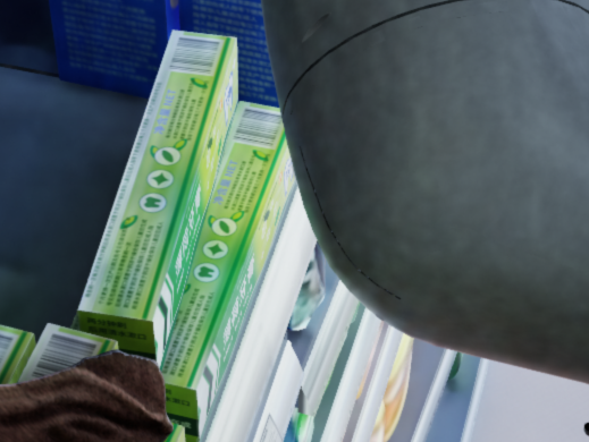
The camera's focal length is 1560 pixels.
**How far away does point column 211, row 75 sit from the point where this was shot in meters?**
0.772 metres.

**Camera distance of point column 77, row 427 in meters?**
0.620 metres.

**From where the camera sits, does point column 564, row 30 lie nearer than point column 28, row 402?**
Yes.

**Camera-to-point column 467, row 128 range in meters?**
0.459 metres.

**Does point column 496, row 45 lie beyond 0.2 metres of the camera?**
Yes.

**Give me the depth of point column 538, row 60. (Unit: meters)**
0.469 metres.

